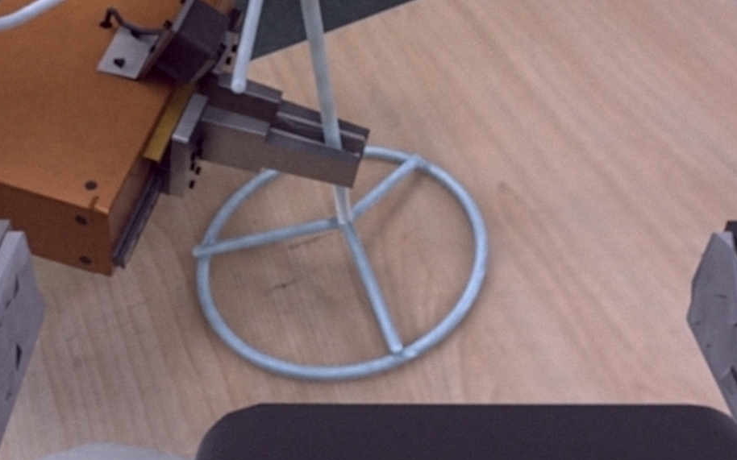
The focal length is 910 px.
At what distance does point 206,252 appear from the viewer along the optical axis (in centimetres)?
44.0

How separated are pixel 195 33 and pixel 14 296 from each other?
0.247 m

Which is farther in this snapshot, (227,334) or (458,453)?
(227,334)

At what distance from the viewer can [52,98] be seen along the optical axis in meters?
0.344

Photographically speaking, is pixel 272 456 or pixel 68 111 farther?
pixel 68 111

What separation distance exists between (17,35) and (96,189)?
86 mm

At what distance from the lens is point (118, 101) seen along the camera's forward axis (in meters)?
0.349

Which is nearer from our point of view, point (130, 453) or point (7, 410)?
point (7, 410)

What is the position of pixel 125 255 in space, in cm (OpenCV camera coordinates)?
(-9.3, 1.0, 34.3)

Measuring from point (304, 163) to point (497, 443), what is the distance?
0.343 m

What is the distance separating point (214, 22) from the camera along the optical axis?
0.346 metres

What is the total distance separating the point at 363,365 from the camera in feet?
1.287

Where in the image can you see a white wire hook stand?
(322, 82)

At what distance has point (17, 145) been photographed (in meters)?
0.328

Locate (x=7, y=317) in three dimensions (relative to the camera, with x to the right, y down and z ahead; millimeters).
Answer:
(-42, 10, 104)

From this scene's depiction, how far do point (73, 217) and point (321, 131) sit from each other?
11.0cm

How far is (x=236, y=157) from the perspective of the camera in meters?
0.379

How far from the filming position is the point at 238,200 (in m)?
0.466
